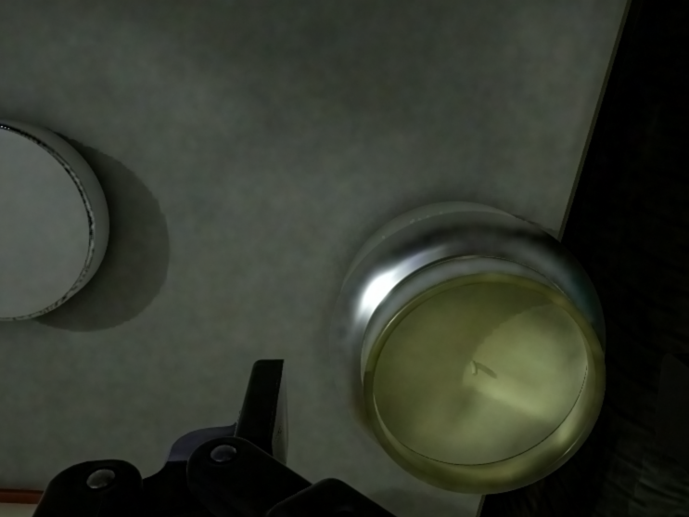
**Please tell me the depth of the round container at column 420, row 355 as seen from the camera. Tell me briefly.**
About 0.183 m.

**Tell me the distance from the camera to the spot at pixel column 141, row 88. Tell me briefly.**
0.210 m from the camera.

**Who's farther from the camera here, the spot at pixel column 410, row 353 or the spot at pixel column 617, row 377? Tell me briefly.**
The spot at pixel column 617, row 377 is deeper.

